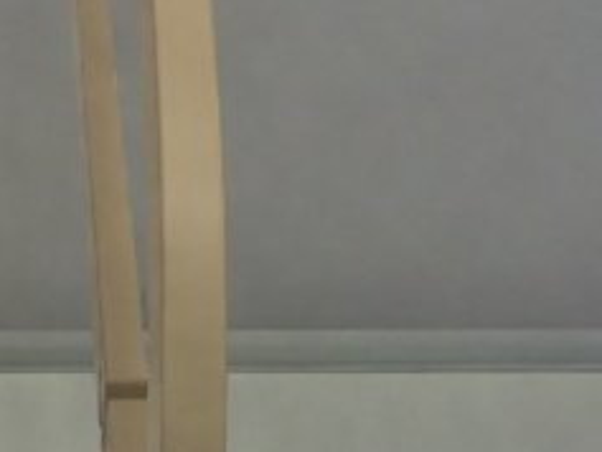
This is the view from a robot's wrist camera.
Judging from the image, how far is the spot at (168, 427) from the spot at (379, 351)? [inches] No need to be exact. Reply in plain English. The vector from the spot at (168, 427) to the spot at (379, 351) has a length of 26 inches.
Give me the depth of the spot at (171, 57). [inches] No need to be exact. Reply in plain English. From where the picture was taken, the spot at (171, 57) is about 6 inches away.
Looking at this photo, what's the depth of the spot at (163, 295)? [inches] No need to be exact. Reply in plain English. The estimated depth of the spot at (163, 295) from the camera is 6 inches.
Quick one: depth of the spot at (102, 311)? [inches] No need to be exact. Reply in plain English. In camera coordinates, the spot at (102, 311) has a depth of 9 inches.
